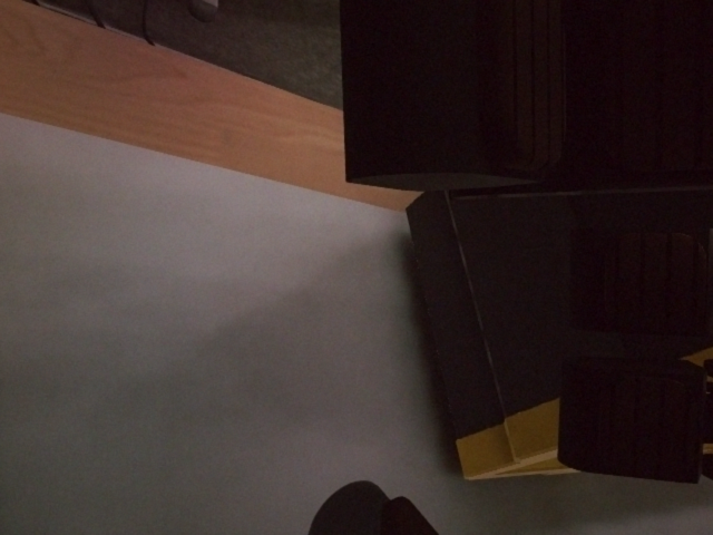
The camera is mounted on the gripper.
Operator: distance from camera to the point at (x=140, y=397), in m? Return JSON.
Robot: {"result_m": 0.225}
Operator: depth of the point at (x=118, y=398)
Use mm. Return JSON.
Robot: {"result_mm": 220}
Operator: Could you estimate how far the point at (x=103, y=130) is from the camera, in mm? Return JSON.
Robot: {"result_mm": 295}
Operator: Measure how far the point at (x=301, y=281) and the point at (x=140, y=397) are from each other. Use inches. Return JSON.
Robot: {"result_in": 3.9}
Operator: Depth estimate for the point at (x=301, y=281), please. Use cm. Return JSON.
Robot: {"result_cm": 29.5}
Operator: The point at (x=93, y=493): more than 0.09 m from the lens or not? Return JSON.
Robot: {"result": true}
